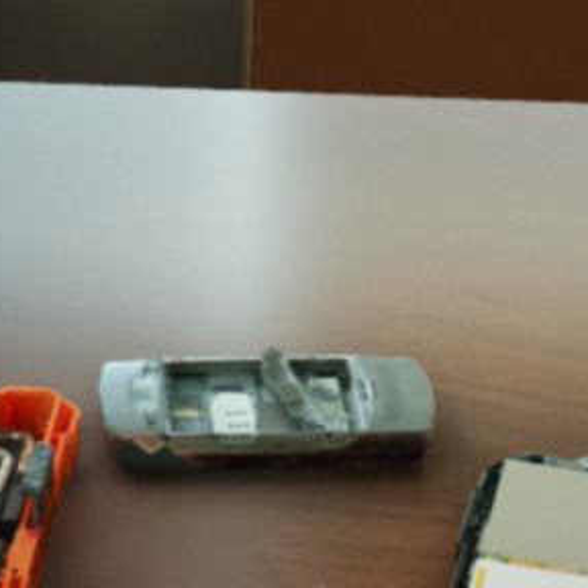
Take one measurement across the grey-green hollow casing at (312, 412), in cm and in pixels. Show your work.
Actual size ~ 10.9 cm
Edges: (98, 416), (434, 410)
Apparent size = sqrt((434 - 98)**2 + (416 - 410)**2) = 336 px
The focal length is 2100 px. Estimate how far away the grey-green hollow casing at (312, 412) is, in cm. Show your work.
Depth = focal length * actual size / apparent size = 2100 * 10.9 / 336 = 68.1 cm
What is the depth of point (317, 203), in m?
0.841
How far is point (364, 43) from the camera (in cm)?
140.3
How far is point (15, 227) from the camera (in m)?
0.802
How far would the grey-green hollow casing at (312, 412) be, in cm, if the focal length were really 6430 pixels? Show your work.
Depth = focal length * actual size / apparent size = 6430 * 10.9 / 336 = 208.6 cm
